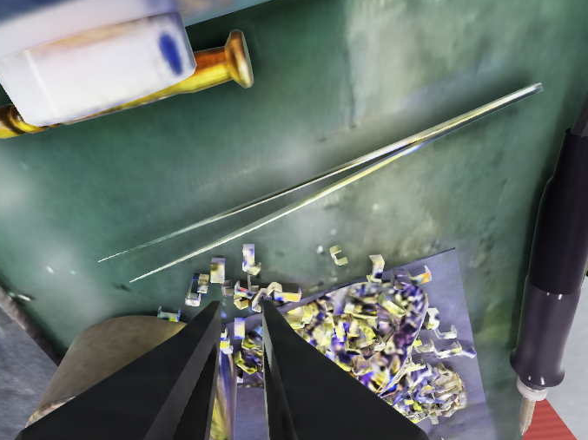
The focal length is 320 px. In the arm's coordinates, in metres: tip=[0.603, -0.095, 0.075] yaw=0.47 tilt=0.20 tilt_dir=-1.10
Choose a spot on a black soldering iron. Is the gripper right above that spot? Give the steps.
Black soldering iron: pixel (556, 275)
Going straight down, the gripper lands at: (244, 261)
Offset right in the picture ~ 0.135 m
Offset up in the picture ~ 0.001 m
Picture right, in the arm's axes = (cos(yaw), sin(yaw)) = (cos(0.47), sin(0.47)) = (0.892, 0.453)
Picture up, in the arm's axes = (-sin(yaw), cos(yaw)) = (-0.453, 0.892)
Move = offset right * picture right + offset up * picture up = 0.135 * (0.892, 0.453) + 0.001 * (-0.453, 0.892) = (0.120, 0.062) m
Goal = tip + move = (0.603, -0.095) + (0.120, 0.062) = (0.723, -0.033) m
Distance to move = sqrt(0.120**2 + 0.062**2) = 0.135 m
Lined up (within 0.02 m)? 0.135 >= 0.02, so no
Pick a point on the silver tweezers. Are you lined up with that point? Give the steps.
Silver tweezers: pixel (515, 96)
Going straight down, the gripper lands at: (244, 261)
Offset right in the picture ~ 0.091 m
Offset up in the picture ~ 0.074 m
Picture right, in the arm's axes = (cos(yaw), sin(yaw)) = (cos(0.47), sin(0.47)) = (0.892, 0.453)
Picture up, in the arm's axes = (-sin(yaw), cos(yaw)) = (-0.453, 0.892)
Move = offset right * picture right + offset up * picture up = 0.091 * (0.892, 0.453) + 0.074 * (-0.453, 0.892) = (0.048, 0.107) m
Goal = tip + move = (0.603, -0.095) + (0.048, 0.107) = (0.651, 0.012) m
Distance to move = sqrt(0.048**2 + 0.107**2) = 0.117 m
Lined up (within 0.02 m)? 0.117 >= 0.02, so no
